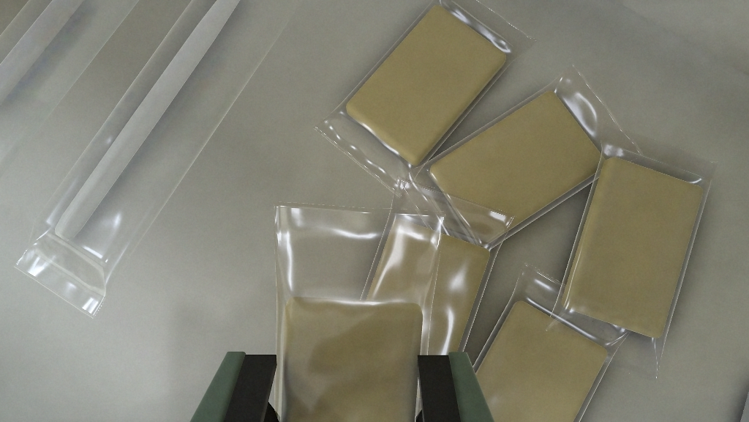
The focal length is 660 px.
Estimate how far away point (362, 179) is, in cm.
23.9
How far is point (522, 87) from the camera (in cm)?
24.5
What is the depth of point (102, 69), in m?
0.25
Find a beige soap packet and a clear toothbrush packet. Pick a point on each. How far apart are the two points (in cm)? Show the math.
Beige soap packet: at (648, 243), depth ~ 21.6 cm
Clear toothbrush packet: at (93, 253), depth ~ 22.4 cm
Gap across the image ~ 18.5 cm
Depth gap = 22.4 - 21.6 = 0.8 cm
Straight-line distance = sqrt(gap across the image**2 + depth gap**2) = sqrt(18.5**2 + 0.8**2) = 18.5 cm
